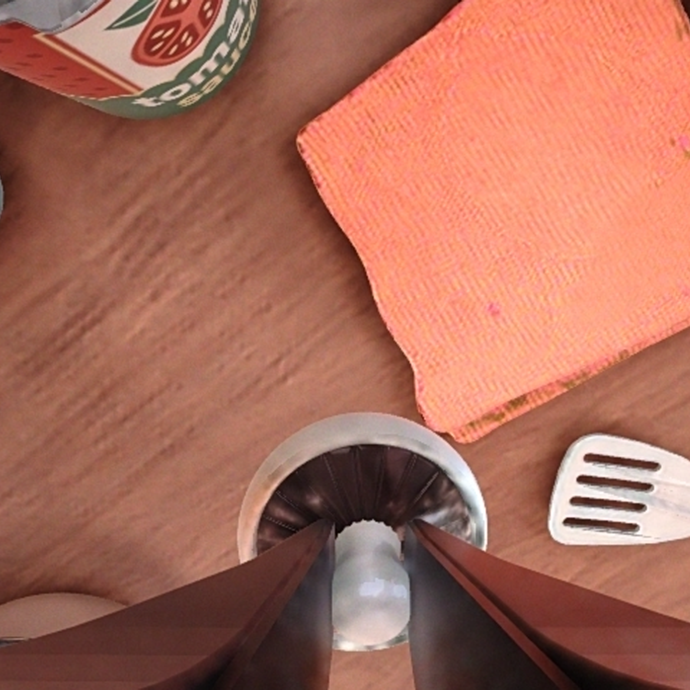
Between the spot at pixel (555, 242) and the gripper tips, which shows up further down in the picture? In the picture, the gripper tips appear further down.
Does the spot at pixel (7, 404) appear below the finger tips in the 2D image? No.
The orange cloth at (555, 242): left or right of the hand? It's right for the orange cloth at (555, 242).
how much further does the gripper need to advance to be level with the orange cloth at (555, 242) About 84 millimeters, forward only.
